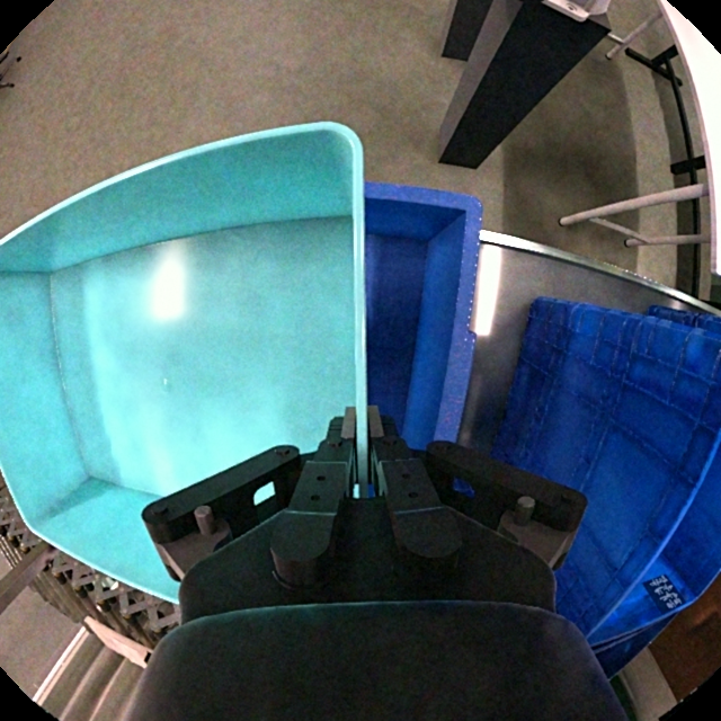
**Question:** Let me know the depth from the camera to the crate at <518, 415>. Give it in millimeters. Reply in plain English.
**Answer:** Seen from the camera, the crate at <518, 415> lies at a depth of 597 mm.

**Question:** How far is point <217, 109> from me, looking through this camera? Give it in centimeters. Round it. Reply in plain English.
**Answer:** Seen from the camera, point <217, 109> lies at a depth of 94 cm.

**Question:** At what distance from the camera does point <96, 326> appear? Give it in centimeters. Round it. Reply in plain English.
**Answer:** The z-distance from the camera to point <96, 326> is 22 cm.

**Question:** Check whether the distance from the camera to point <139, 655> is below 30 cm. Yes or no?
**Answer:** No.

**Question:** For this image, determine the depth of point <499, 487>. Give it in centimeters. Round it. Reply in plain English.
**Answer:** Seen from the camera, point <499, 487> lies at a depth of 8 cm.

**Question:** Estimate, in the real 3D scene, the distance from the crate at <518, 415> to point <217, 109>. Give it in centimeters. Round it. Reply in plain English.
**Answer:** Going straight from the crate at <518, 415> to point <217, 109> covers 146 cm.

